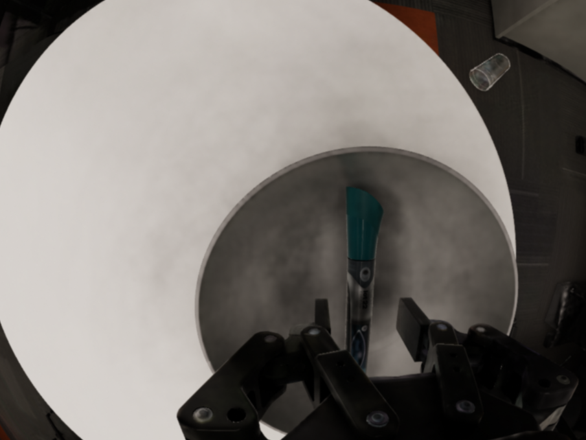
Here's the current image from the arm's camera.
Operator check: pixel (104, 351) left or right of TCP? left
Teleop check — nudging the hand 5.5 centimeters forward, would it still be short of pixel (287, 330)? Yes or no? No
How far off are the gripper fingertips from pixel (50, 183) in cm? 28.4
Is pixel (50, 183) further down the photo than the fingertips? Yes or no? No
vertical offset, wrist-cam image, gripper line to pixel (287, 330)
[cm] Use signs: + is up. -2.6
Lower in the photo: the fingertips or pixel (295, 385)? Pixel (295, 385)
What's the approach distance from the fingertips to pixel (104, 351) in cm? 3.3
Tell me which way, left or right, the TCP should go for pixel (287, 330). left
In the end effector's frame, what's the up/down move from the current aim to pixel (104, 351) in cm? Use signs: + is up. -6.9
